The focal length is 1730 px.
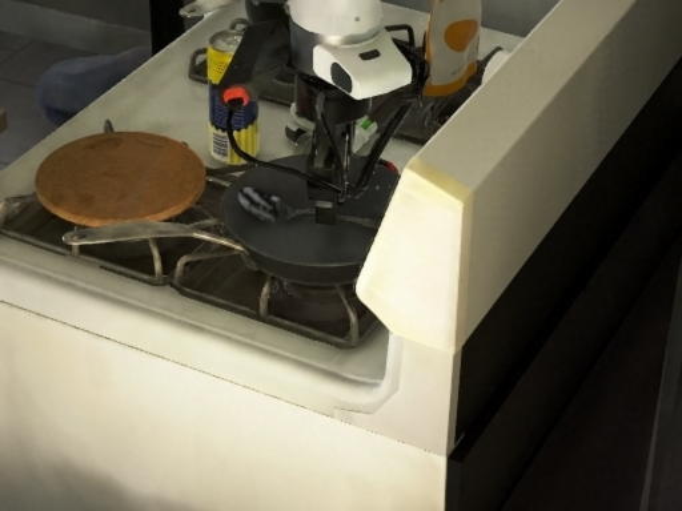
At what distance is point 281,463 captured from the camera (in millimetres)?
1701

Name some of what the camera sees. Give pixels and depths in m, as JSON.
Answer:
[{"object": "grate", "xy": [368, 334], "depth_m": 1.698}, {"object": "brown round wooden board", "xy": [93, 181], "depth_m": 1.836}]

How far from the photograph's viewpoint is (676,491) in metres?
2.68

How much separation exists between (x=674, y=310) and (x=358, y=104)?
842 mm

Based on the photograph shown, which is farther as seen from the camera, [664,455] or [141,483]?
[664,455]

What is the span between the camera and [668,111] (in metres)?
2.02

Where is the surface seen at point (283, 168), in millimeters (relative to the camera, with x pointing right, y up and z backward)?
(-54, 81, -1611)

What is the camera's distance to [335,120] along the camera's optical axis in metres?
1.68

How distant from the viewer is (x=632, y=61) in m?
1.80

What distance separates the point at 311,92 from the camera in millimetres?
1666

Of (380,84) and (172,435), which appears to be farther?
(172,435)

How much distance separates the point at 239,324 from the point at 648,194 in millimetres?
541

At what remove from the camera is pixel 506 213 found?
5.085 feet

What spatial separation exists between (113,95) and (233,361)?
1.748 ft

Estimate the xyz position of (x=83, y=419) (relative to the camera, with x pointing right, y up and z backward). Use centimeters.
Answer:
(-27.0, -17.2, -181.0)

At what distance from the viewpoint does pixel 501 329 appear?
5.388 feet

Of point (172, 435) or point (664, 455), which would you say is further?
point (664, 455)

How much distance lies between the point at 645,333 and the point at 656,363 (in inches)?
5.22
